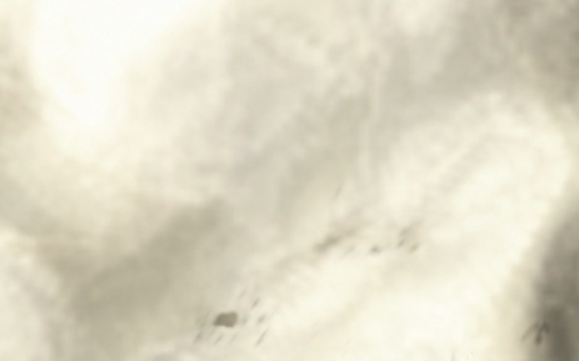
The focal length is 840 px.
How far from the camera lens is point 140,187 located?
84 mm

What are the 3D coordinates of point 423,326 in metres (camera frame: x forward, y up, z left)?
(0.088, -0.015, -0.014)

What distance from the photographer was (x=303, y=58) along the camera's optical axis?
0.077 m

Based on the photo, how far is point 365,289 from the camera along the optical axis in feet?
0.332

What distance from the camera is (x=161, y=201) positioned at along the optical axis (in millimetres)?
86

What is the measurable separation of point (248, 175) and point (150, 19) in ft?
0.072

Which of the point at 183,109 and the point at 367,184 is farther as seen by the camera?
the point at 367,184

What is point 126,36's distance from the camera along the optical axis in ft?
0.243

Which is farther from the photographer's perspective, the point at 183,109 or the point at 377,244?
the point at 377,244

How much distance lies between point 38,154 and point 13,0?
15mm

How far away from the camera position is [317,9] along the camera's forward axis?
0.074 m

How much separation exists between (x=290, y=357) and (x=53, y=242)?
3.5 centimetres

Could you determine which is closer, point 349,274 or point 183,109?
point 183,109

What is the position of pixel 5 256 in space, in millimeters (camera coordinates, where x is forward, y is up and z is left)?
(76, -7, 26)

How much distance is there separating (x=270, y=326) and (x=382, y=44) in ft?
0.139

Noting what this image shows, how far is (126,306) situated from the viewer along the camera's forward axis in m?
0.092

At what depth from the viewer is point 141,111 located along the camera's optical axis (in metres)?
0.079

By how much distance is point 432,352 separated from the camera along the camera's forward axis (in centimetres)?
8.8

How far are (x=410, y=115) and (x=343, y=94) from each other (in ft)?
0.035

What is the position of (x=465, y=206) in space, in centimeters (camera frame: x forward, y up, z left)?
(9.7, -0.3, -2.0)
